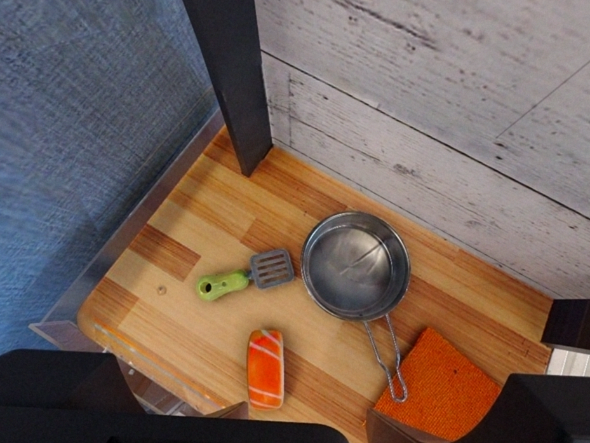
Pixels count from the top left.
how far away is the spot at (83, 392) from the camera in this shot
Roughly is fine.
4 cm.

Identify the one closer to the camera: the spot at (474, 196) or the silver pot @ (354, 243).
The spot at (474, 196).

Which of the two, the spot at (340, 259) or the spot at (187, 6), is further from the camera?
The spot at (340, 259).

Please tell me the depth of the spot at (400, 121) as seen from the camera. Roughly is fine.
18 cm.

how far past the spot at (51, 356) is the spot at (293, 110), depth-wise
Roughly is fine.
19 cm.

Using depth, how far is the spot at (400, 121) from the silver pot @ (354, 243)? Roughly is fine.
13 cm.

